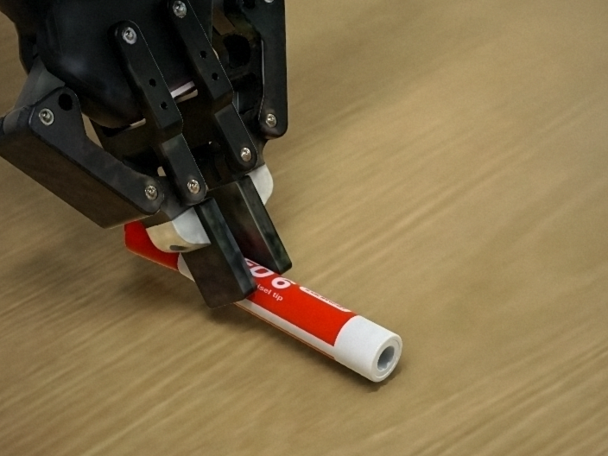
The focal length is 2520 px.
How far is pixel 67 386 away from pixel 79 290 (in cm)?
5.7

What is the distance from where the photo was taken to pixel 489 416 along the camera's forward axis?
867 millimetres

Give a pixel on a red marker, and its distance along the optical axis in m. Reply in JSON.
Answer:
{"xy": [274, 292], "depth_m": 0.890}

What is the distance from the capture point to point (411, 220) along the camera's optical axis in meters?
0.965

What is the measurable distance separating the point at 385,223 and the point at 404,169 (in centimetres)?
3.9

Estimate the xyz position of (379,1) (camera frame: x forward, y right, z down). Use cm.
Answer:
(110.5, 3.3, -10.0)

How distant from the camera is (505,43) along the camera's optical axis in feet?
3.532

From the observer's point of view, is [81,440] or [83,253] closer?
[81,440]

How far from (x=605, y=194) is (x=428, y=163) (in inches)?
2.80

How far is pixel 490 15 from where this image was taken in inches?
43.17

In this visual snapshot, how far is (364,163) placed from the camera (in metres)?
0.997

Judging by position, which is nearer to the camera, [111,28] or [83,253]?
[111,28]

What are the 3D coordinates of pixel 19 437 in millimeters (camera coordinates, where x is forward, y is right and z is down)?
(853, -97, 71)

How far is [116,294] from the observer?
92.2 centimetres

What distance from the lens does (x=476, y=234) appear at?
958 millimetres

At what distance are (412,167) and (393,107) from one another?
0.149 feet

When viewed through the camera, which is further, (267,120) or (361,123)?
(361,123)

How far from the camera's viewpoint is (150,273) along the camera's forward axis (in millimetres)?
933
